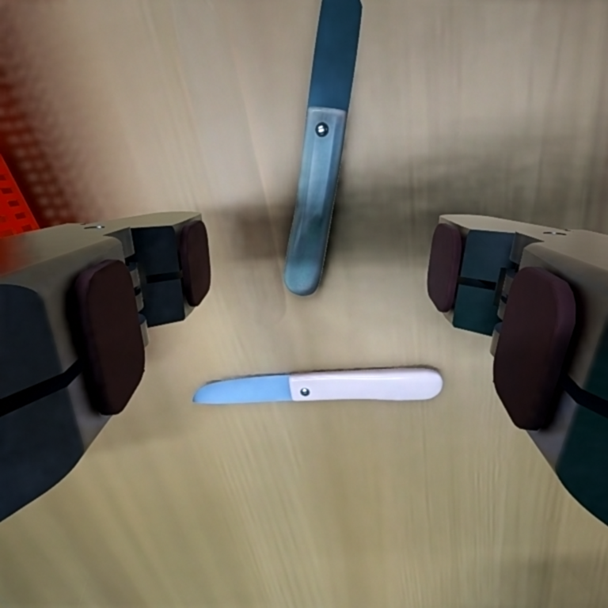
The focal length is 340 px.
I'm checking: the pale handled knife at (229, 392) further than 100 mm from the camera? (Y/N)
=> Y
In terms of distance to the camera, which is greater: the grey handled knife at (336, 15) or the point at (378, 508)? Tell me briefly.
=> The point at (378, 508) is deeper.
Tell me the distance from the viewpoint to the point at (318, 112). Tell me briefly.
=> Depth: 170 mm.
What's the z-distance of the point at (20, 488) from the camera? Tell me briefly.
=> It's roughly 53 mm from the lens.
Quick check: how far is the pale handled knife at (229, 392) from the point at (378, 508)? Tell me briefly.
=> Estimated: 160 mm.
